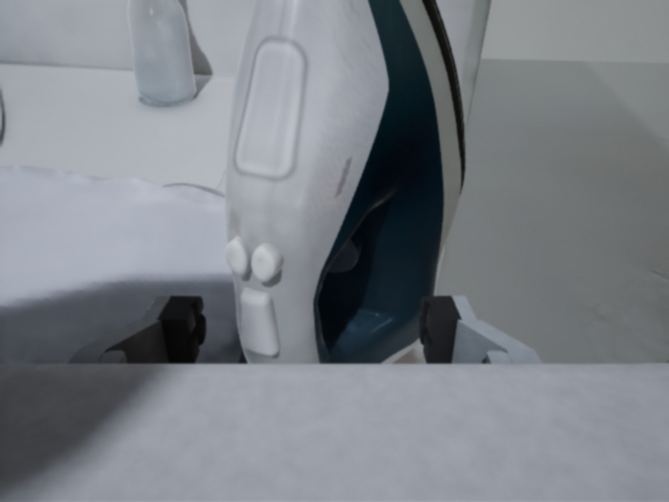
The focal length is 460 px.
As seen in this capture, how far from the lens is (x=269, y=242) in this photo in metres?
0.144

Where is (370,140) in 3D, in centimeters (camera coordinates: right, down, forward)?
(1.2, -3.6, 15.1)

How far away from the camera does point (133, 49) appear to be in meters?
0.549

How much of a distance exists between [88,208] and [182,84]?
292mm

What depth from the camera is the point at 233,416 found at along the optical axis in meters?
0.096

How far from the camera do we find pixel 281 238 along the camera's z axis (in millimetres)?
144

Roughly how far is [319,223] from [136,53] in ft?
1.672

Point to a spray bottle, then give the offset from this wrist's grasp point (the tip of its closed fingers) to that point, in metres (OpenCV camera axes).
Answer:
(158, 51), offset (-0.196, -0.251, 0.367)

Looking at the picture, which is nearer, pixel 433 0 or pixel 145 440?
pixel 145 440

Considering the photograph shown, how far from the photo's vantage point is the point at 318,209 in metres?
0.146

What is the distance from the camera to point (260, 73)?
0.135 m

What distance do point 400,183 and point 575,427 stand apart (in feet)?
0.349

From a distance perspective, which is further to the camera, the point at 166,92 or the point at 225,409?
the point at 166,92

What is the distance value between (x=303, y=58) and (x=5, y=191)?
33.4 centimetres

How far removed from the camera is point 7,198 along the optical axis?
353mm

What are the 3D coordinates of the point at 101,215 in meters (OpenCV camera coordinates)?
(-0.164, -0.025, 0.326)

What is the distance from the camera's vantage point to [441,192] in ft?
0.672

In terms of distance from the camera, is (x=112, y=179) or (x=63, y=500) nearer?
(x=63, y=500)
